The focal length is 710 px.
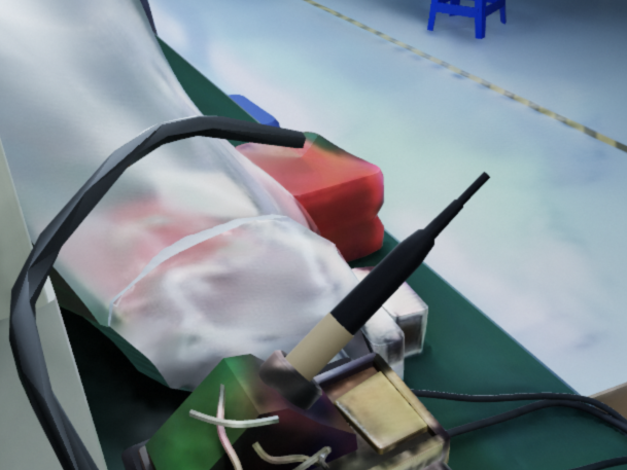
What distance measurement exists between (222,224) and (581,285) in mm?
1572

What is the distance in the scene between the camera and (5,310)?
0.221 meters

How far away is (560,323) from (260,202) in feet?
4.618

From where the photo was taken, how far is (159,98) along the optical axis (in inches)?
27.06

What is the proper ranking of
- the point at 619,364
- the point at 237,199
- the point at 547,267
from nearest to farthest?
the point at 237,199 < the point at 619,364 < the point at 547,267

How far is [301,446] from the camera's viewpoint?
34.6 cm

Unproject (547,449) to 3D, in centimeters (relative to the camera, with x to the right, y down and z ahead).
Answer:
(16.3, 15.0, 49.7)

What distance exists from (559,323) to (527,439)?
4.366 feet

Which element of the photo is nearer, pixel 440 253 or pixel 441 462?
pixel 441 462

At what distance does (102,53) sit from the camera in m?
0.763

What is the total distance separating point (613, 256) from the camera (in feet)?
6.529

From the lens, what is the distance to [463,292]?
1874 millimetres

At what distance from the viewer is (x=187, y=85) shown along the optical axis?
3.788ft

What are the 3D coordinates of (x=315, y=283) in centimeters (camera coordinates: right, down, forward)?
(0.1, 3.2, 47.2)

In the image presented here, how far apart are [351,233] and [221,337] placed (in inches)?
9.30

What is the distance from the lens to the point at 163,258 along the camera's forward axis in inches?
20.28

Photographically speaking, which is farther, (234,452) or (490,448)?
(490,448)

